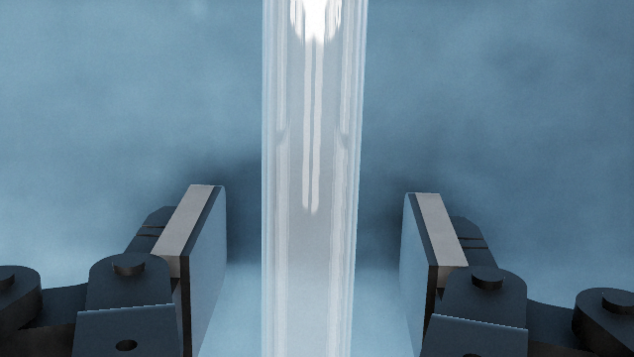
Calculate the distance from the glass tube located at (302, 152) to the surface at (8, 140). 0.067 m
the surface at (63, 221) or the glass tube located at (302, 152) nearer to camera the glass tube located at (302, 152)
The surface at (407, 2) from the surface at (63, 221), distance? 0.088 m
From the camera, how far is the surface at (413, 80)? 0.155 m
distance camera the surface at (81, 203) 0.165 m
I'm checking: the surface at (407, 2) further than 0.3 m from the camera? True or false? false
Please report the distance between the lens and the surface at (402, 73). 0.154 m
